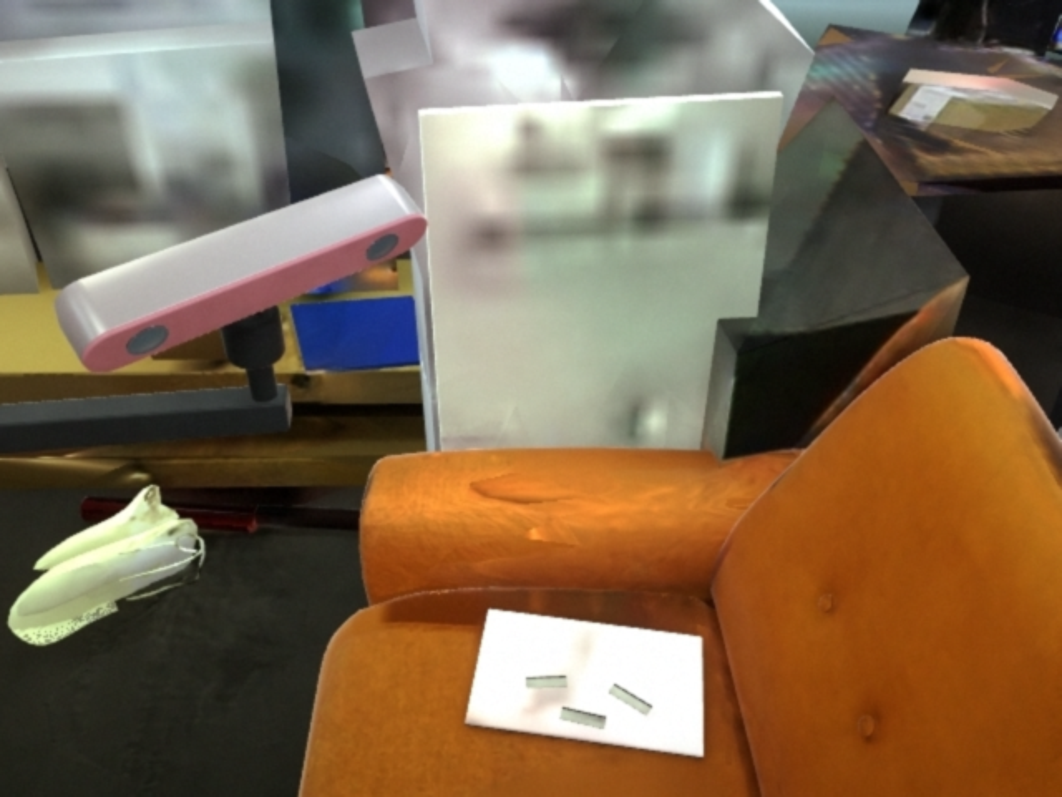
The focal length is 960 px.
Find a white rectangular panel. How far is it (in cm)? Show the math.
Location: (540, 648)
Edge pixels: (476, 666), (703, 697)
Span in pixels = sqrt((703 - 476)^2 + (697 - 666)^2) = 229 px
Real span: about 30.0 cm
Distance = focal length * real span / span in pixels = 960 * 30.0 / 229 = 125.8 cm
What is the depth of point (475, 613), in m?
1.352
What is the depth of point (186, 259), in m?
0.419
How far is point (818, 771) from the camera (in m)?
1.028
